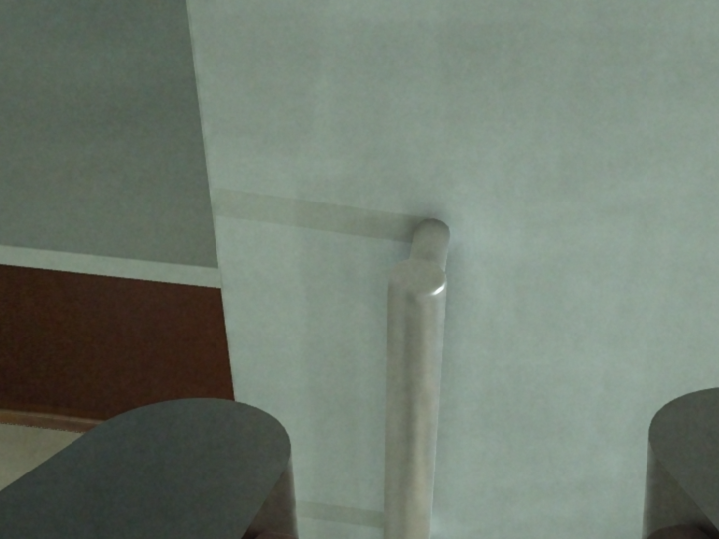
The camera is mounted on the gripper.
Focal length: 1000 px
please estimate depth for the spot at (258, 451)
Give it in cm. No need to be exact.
Looks like 9 cm.
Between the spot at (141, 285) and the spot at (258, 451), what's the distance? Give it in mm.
It's about 840 mm.
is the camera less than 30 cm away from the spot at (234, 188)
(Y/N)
Y.
